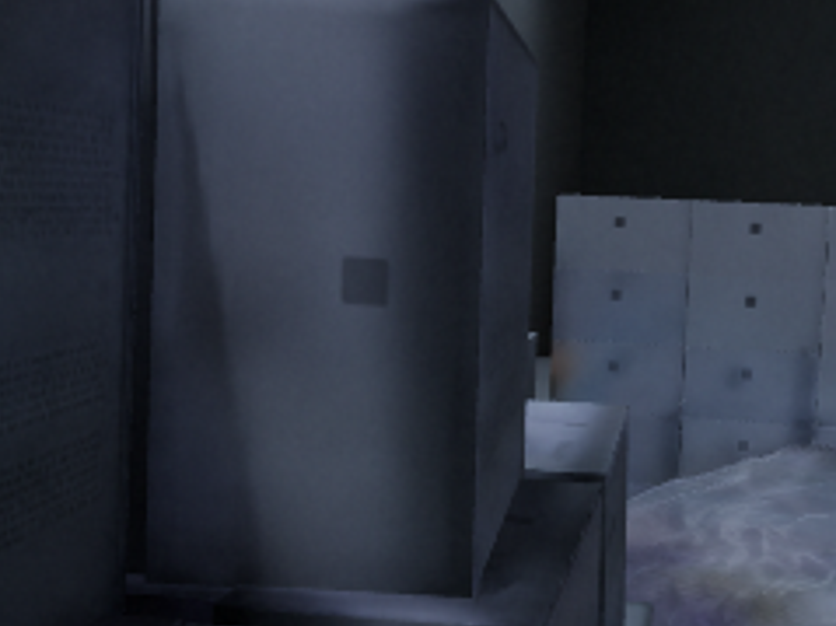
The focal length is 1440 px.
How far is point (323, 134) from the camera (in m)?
0.19
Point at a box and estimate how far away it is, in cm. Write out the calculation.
Pixel: (659, 295)
Edges: (552, 303), (685, 309)
Size in pixels = sqrt((685 - 552)**2 + (309 - 303)**2) = 133 px
Physical size ~ 8.1 cm
Distance = focal length * physical size / size in pixels = 1440 * 8.1 / 133 = 87.7 cm
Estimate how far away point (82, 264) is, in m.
0.17
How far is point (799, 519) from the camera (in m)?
0.75
